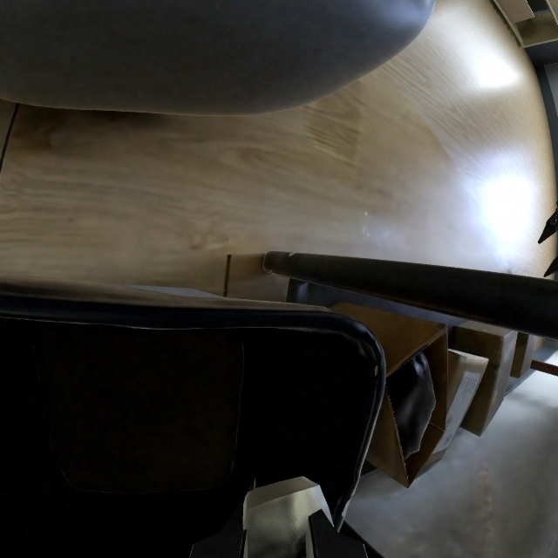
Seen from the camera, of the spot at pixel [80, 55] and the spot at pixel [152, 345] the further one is the spot at pixel [152, 345].
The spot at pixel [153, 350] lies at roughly 195 millimeters from the camera.
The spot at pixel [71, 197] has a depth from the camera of 249 millimeters.
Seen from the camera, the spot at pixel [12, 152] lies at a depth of 202 millimeters.
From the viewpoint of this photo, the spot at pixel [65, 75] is 125 millimeters away.
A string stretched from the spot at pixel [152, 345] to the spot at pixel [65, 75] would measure 211 millimeters.
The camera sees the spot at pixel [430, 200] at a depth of 529 millimeters.
